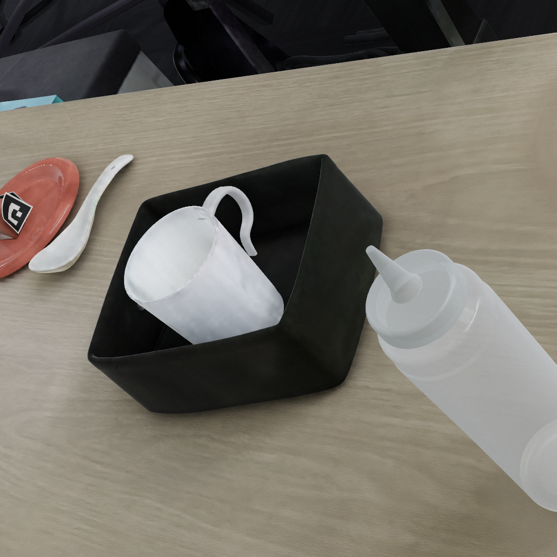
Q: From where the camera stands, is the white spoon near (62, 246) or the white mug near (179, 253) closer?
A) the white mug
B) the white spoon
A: A
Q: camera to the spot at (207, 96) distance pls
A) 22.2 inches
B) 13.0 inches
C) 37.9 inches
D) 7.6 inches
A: C
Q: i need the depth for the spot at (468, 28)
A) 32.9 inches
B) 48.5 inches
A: B
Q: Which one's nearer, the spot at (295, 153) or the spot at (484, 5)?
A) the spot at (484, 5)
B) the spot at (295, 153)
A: B
